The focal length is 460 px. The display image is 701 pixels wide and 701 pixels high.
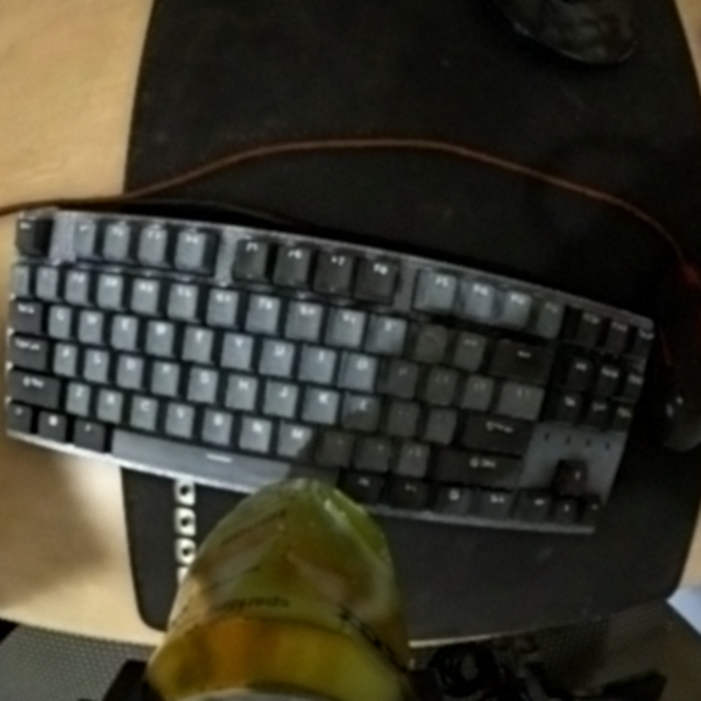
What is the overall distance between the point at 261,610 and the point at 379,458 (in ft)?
0.446

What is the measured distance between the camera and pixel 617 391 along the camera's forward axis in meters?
0.221

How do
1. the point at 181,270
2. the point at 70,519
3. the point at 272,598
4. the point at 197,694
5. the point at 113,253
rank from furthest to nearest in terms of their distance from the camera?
the point at 70,519 → the point at 181,270 → the point at 113,253 → the point at 272,598 → the point at 197,694

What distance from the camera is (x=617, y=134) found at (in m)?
0.245

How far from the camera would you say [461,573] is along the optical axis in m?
0.253

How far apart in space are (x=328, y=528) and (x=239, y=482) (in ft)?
0.303

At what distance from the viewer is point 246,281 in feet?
0.696

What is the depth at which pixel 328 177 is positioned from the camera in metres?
0.236

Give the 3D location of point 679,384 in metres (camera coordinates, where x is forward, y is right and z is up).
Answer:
(0.226, 0.196, -0.017)

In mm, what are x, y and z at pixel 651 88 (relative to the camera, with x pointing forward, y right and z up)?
(247, 217, 190)

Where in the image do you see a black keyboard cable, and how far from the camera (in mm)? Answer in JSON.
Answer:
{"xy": [284, 223], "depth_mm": 229}

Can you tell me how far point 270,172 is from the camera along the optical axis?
234 mm

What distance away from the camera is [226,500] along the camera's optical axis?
0.789 feet

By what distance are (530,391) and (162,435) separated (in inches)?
7.24

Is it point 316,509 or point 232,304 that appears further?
point 232,304

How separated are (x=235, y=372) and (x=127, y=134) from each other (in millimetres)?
159

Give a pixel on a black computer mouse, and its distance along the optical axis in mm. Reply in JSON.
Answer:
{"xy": [694, 328], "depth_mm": 223}

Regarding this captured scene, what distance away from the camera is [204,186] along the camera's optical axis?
0.231 metres

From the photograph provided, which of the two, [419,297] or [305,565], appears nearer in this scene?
[305,565]
